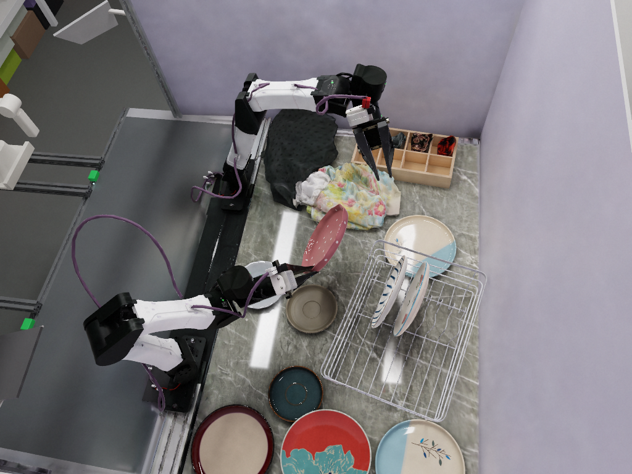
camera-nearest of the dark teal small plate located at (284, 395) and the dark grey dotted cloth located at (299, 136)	the dark teal small plate
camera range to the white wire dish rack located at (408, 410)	1.19 metres
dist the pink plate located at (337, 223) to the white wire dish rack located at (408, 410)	0.47 metres
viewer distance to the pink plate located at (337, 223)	1.31 metres
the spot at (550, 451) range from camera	0.74 metres
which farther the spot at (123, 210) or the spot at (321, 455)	the spot at (123, 210)
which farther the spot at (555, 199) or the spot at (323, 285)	the spot at (323, 285)
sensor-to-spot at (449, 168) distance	1.65 metres
